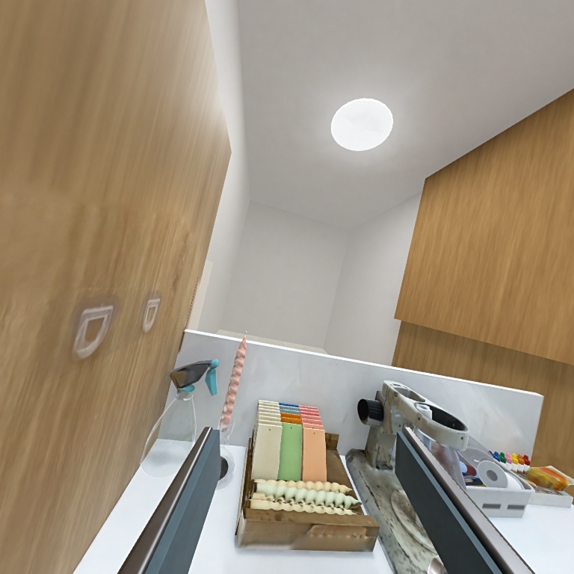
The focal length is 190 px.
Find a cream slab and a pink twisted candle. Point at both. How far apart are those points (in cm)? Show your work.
Cream slab: pixel (268, 465), depth ≈ 36.9 cm
Pink twisted candle: pixel (234, 382), depth ≈ 39.9 cm
Offset across the image ≈ 16.0 cm
Depth offset = 39.9 - 36.9 = 3.0 cm
Straight-line distance = √(offset across the image² + depth offset²) = √(16.0² + 3.0²) = 16.3 cm
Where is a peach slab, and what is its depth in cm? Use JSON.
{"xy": [312, 447], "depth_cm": 40.7}
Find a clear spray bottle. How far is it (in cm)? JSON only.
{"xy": [167, 447], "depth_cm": 35.7}
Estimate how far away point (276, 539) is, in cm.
29.7
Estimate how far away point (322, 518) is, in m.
0.313
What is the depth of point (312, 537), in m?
0.305
